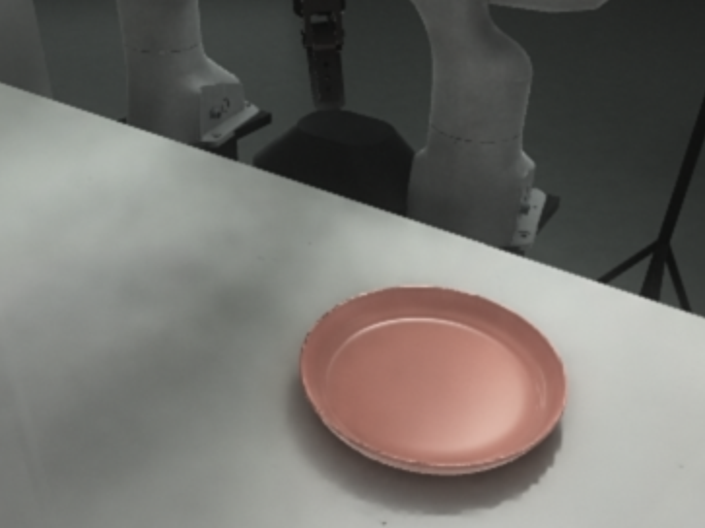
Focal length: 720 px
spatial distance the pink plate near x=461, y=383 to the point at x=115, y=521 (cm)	26.1
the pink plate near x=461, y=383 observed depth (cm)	54.8
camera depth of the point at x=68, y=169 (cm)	83.1
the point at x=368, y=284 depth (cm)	66.3
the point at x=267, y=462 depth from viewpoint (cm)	48.3
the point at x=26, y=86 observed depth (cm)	130.3
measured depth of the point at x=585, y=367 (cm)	57.5
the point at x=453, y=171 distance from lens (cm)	82.8
